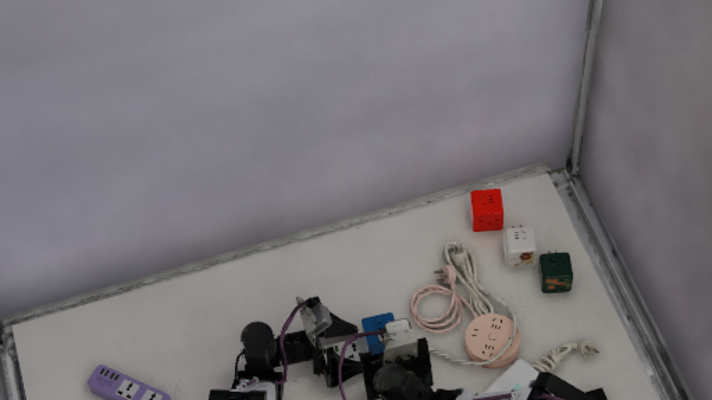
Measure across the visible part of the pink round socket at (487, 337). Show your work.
Real size ≈ 8.1 cm
Edge pixels: (464, 336), (508, 339)
Apparent size = √((508 − 464)² + (339 − 336)²) = 44 px
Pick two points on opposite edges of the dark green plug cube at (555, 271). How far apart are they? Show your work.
Real size ≈ 8.0 cm
Edge pixels: (555, 250), (555, 292)
Apparent size = 292 − 250 = 42 px
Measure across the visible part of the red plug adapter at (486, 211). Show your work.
Real size ≈ 8.1 cm
Edge pixels: (486, 190), (486, 231)
Apparent size = 231 − 190 = 41 px
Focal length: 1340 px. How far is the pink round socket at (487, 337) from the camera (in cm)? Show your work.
Depth = focal length × real size / apparent size = 1340 × 8.1 / 44 = 246.7 cm
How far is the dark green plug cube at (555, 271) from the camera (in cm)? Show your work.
Depth = focal length × real size / apparent size = 1340 × 8.0 / 42 = 255.2 cm
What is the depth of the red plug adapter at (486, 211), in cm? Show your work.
Depth = focal length × real size / apparent size = 1340 × 8.1 / 41 = 264.7 cm
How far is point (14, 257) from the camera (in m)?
2.500
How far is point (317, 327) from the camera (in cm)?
232.4
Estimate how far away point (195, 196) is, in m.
2.511
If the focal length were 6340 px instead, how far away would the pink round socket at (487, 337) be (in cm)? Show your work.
Depth = focal length × real size / apparent size = 6340 × 8.1 / 44 = 1167.1 cm
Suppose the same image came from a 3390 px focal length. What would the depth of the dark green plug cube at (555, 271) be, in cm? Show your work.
Depth = focal length × real size / apparent size = 3390 × 8.0 / 42 = 645.7 cm
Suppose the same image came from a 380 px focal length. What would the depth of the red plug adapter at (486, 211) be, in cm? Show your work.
Depth = focal length × real size / apparent size = 380 × 8.1 / 41 = 75.1 cm
